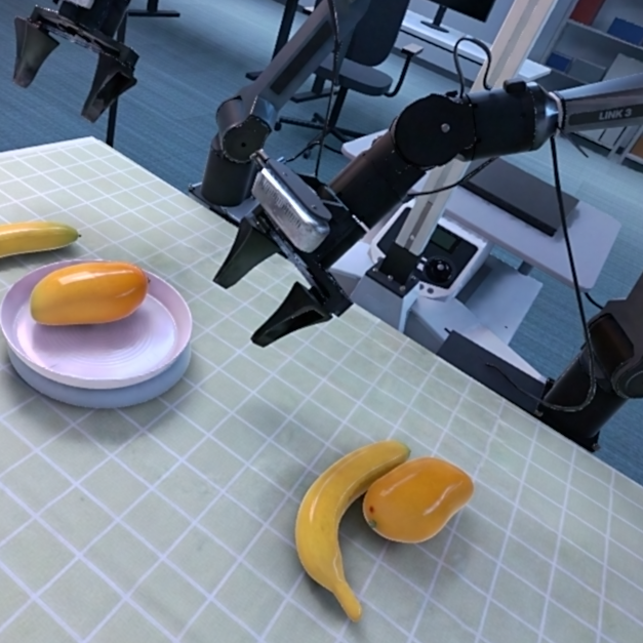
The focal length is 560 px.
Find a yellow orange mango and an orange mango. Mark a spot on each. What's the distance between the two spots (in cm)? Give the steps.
Yellow orange mango: pixel (405, 510), depth ≈ 47.5 cm
Orange mango: pixel (106, 285), depth ≈ 54.9 cm
Offset in the image plane ≈ 33.9 cm
Depth offset = 54.9 - 47.5 = 7.4 cm
Distance = √(offset in the image plane² + depth offset²) = √(33.9² + 7.4²) = 34.7 cm
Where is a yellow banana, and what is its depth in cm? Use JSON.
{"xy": [388, 455], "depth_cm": 53.8}
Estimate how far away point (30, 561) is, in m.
0.405
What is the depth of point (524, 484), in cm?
60.6
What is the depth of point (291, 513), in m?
0.498
